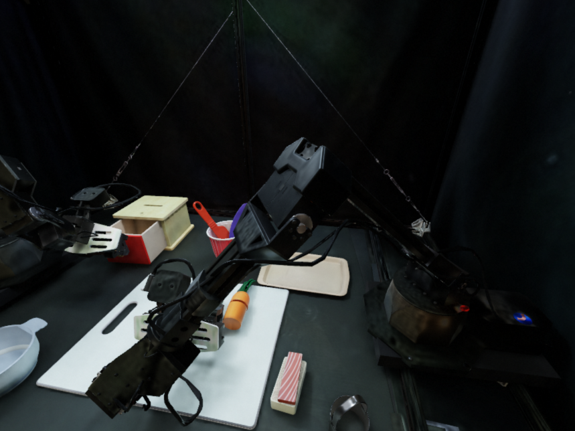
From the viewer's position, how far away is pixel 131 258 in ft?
2.188

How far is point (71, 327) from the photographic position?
50.5 centimetres

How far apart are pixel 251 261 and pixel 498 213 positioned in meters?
0.545

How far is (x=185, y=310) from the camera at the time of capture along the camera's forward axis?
27.5cm

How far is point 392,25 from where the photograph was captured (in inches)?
24.79

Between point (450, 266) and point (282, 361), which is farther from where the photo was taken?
point (282, 361)

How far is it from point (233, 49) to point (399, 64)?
0.457m

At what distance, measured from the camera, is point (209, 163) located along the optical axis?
888mm

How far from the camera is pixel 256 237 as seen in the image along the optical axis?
0.790 ft

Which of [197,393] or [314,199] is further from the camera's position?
[197,393]

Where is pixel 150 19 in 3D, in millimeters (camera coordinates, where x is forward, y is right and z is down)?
(731, -376, -543)

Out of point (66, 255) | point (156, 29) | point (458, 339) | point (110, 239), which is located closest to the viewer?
point (458, 339)

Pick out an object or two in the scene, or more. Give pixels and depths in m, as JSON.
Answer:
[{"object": "toy sushi", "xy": [288, 378], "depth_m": 0.372}, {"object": "red utensil", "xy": [223, 233], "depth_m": 0.668}, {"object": "wooden box", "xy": [165, 219], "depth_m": 0.707}]

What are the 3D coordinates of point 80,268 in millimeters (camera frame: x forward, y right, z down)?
(673, -540, 143)

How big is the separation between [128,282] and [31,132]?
1.852 ft

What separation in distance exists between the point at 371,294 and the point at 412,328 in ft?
0.379

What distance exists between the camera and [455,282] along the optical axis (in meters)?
0.350

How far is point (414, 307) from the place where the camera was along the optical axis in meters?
0.390
